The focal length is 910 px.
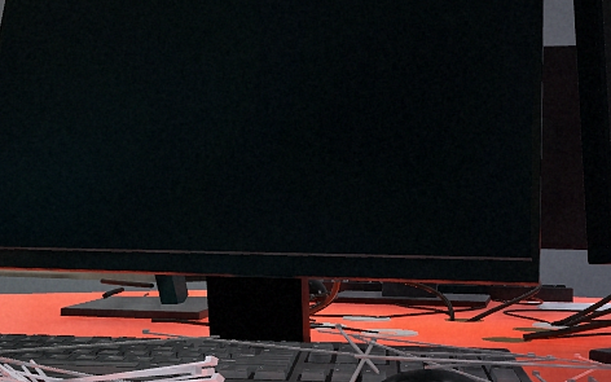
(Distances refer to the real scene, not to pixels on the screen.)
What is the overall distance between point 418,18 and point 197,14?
0.186m

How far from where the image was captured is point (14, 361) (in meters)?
0.468

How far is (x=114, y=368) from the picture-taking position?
566 mm

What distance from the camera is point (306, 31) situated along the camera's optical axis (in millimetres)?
715

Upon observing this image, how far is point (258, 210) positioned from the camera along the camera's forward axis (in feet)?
2.249

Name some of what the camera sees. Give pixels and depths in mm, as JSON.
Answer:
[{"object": "black monitor", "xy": [303, 119], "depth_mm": 695}]

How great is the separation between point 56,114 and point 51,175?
5.4 centimetres

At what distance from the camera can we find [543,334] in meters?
0.919

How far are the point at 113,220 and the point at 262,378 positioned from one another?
0.227m

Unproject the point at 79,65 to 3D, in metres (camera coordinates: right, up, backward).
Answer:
(-0.191, 0.106, -0.773)

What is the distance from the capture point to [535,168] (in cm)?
63.0

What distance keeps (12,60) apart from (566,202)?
37.53 inches

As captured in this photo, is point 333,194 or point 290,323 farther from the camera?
point 290,323

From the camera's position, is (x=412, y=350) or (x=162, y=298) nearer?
(x=412, y=350)

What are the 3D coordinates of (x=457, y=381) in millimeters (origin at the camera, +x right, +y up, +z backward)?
(76, -95, -457)

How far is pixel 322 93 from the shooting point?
69.6 centimetres

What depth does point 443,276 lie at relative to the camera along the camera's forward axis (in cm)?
62.8
